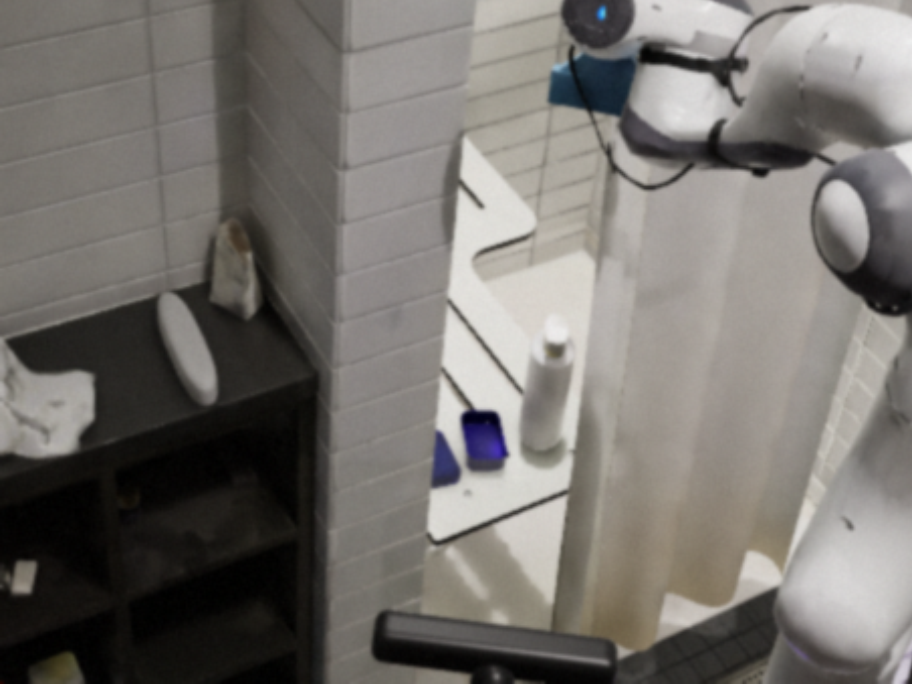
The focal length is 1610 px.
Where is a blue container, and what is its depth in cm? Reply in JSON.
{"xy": [491, 457], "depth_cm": 245.4}
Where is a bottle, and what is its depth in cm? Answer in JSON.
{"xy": [543, 418], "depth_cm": 242.6}
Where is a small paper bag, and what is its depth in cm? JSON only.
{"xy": [233, 281], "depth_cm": 198.8}
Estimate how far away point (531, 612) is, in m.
2.85
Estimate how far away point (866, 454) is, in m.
1.27
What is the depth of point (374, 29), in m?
1.61
